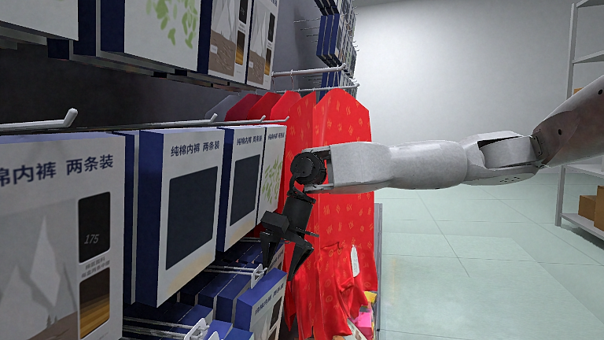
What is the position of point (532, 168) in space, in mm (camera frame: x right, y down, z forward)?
(467, -2, 622)

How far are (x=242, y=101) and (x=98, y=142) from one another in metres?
0.636

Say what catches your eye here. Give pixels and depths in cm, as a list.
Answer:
- dark blue box [249, 312]: 50.0 cm

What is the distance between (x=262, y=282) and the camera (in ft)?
1.856

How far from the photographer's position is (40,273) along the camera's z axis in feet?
0.709

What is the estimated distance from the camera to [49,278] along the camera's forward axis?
0.733 ft

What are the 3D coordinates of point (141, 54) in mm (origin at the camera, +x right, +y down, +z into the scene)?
(-174, -124, 332)

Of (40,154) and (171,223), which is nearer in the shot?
(40,154)

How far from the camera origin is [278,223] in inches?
20.70

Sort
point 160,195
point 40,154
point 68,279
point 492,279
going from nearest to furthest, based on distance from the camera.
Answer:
1. point 40,154
2. point 68,279
3. point 160,195
4. point 492,279

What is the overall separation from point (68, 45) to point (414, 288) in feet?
5.864

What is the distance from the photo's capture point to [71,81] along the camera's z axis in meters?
0.497

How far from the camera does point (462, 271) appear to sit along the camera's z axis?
1.847 metres

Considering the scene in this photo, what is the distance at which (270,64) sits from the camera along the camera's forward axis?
682mm

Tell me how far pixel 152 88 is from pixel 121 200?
1.565 feet

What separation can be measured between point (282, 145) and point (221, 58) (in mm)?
263

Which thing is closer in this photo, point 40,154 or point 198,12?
point 40,154

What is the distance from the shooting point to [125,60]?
356 mm
